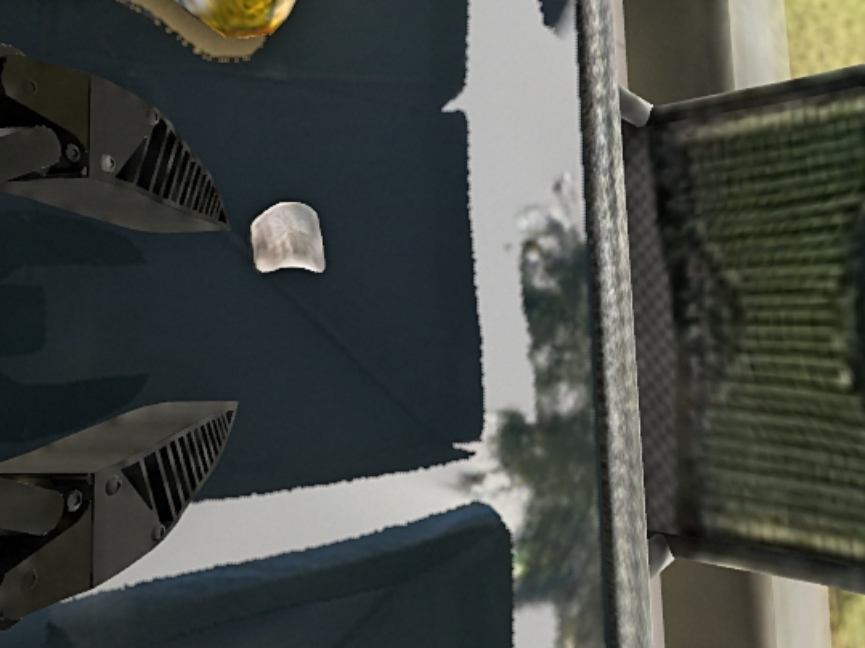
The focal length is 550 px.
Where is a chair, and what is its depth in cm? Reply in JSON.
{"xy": [779, 352], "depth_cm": 54.2}
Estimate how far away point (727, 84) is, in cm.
155.8
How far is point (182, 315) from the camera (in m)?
0.221
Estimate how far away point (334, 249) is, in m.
0.267
